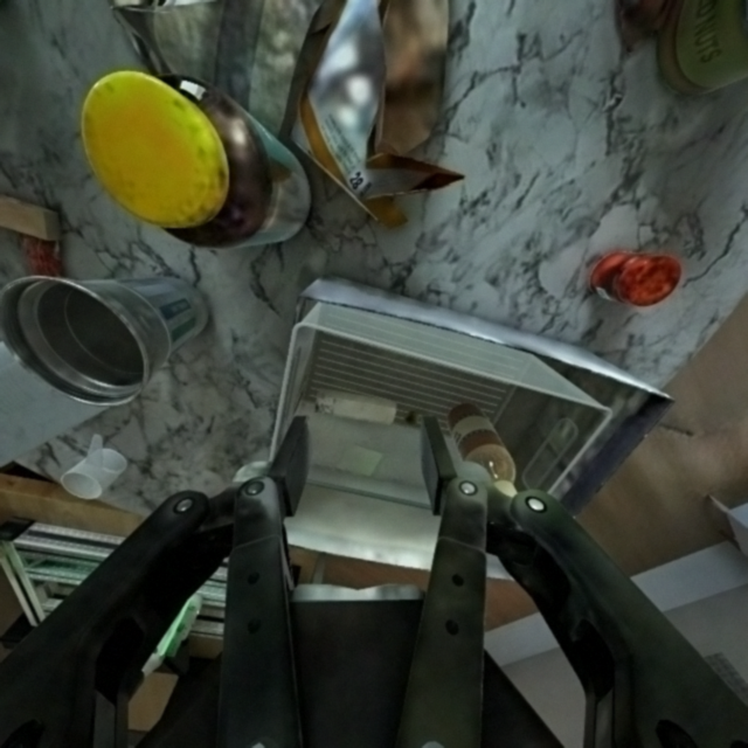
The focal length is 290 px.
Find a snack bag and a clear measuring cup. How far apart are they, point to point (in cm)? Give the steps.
Snack bag: at (389, 46), depth ~ 20.0 cm
Clear measuring cup: at (82, 485), depth ~ 39.1 cm
Gap across the image ~ 54.8 cm
Depth gap = 39.1 - 20.0 = 19.1 cm
Straight-line distance = sqrt(gap across the image**2 + depth gap**2) = sqrt(54.8**2 + 19.1**2) = 58.0 cm
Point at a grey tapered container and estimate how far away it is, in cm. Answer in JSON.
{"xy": [99, 357], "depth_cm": 25.7}
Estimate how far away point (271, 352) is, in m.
0.341
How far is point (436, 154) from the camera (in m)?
0.258
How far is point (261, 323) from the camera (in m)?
0.326
